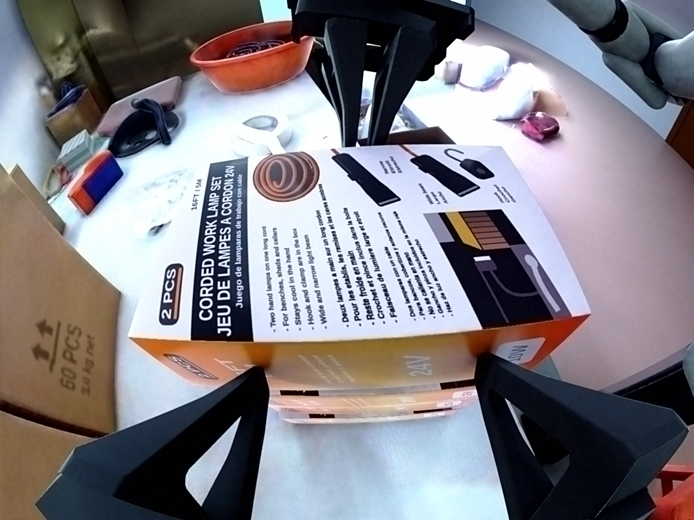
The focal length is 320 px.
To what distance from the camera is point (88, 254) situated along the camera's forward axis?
18.13 inches

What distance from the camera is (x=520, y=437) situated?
3.25 inches

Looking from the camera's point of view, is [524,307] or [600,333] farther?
[600,333]

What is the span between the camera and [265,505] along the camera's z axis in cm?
25.2

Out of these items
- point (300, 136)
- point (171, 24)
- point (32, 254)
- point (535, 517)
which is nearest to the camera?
point (535, 517)

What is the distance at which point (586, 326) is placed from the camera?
1.021 meters

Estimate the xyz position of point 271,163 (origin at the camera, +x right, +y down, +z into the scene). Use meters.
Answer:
(-0.037, -0.048, 0.150)

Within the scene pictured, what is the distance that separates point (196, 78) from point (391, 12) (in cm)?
102.1

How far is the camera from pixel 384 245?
0.112 metres

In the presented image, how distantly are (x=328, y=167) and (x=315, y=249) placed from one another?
50mm

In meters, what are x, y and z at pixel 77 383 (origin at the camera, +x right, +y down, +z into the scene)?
(-0.309, 0.141, 0.256)

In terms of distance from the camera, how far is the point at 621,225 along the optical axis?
4.226ft

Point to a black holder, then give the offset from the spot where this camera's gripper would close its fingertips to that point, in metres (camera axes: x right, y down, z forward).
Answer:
(155, 121), offset (-0.490, -0.391, 0.541)

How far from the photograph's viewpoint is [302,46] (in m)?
0.672

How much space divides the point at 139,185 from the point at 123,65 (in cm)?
95.4

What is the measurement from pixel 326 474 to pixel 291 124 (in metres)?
0.606

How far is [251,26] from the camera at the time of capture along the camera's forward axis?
0.797 metres

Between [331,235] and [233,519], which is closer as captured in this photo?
[233,519]
